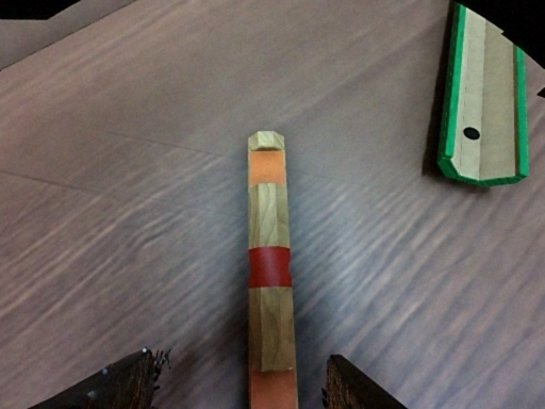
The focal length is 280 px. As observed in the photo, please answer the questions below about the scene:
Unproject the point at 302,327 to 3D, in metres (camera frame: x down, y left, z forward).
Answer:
(0.060, -0.015, 0.138)

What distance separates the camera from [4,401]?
0.129 meters

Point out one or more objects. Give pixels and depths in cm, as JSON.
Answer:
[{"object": "log", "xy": [269, 238], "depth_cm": 13.2}]

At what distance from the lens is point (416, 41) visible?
0.201 metres

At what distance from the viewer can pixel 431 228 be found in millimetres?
153

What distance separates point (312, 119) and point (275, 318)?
120mm

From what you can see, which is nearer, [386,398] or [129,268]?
[386,398]

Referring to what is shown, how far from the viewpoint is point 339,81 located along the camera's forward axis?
0.622ft

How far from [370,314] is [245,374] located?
0.217ft

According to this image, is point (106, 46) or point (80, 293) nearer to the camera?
point (80, 293)

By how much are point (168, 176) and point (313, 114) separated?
9.7 cm

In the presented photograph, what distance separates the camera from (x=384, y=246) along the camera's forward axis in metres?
0.151

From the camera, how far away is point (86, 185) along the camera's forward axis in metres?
0.166

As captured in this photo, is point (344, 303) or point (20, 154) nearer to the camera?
point (344, 303)

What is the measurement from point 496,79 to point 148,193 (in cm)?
21.6

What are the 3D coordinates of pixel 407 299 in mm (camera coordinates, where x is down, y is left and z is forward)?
(47, -67, 141)

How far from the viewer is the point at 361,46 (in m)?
0.200

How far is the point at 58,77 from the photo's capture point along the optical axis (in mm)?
195
